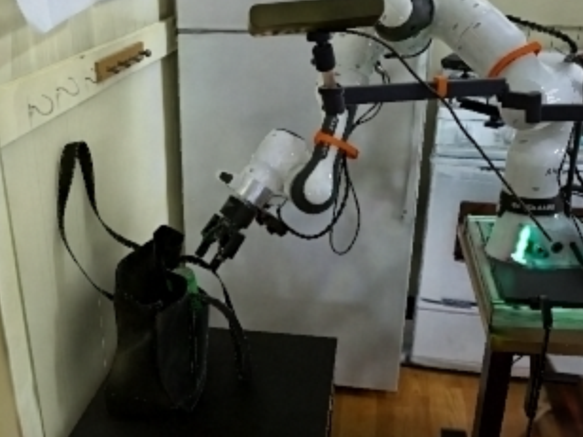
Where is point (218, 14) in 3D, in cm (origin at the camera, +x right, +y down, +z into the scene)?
(-20.8, -56.1, 214.3)

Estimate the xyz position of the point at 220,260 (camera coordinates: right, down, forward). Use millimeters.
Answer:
(-157, 92, 1625)

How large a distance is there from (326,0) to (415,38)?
0.646m

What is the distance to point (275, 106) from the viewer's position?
2.211 meters

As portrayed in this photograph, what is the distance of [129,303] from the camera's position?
4.935 ft

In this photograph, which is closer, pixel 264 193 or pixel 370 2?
pixel 370 2

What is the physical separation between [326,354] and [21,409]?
2.726 feet

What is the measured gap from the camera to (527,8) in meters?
2.811

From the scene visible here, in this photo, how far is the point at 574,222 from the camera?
1.545 m

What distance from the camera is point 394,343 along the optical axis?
242.3cm

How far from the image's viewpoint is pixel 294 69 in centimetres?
216.9

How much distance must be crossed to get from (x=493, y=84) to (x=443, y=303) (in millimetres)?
1520

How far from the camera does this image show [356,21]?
101.9 centimetres

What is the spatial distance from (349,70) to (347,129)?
0.128m

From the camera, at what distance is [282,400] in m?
1.705
